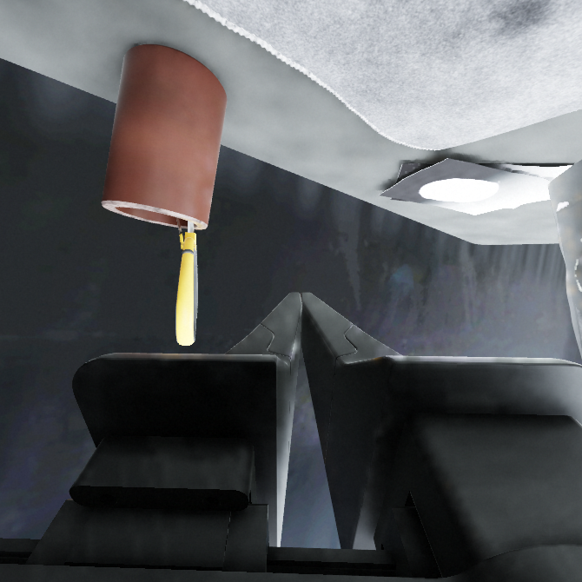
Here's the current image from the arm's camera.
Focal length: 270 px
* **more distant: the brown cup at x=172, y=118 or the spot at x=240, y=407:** The brown cup at x=172, y=118.
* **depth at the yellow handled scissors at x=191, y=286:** 19.4 cm.
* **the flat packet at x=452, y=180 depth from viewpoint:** 30.6 cm.
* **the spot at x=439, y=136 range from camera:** 23.7 cm.
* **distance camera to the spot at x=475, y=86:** 17.7 cm.
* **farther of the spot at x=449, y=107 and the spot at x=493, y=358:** The spot at x=449, y=107.
